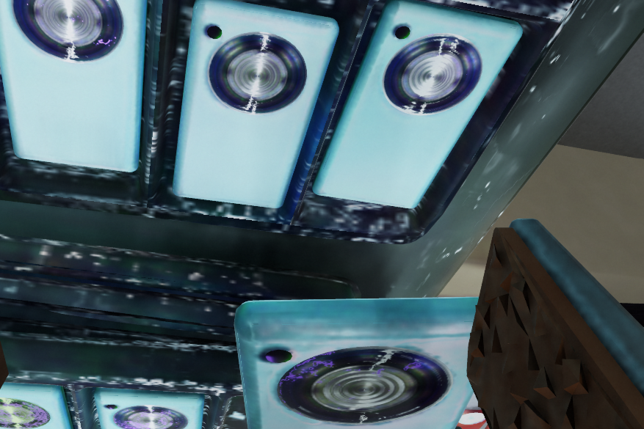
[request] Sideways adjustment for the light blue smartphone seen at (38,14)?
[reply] Left: 3.1 inches
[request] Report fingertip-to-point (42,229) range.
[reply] 10.4 inches
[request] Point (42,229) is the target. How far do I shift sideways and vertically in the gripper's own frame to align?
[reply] Left: 4.7 inches, then down: 4.3 inches
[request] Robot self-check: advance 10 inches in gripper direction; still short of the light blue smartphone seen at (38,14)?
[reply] No
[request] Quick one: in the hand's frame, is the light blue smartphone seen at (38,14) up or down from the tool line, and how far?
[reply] Up: 0.6 inches
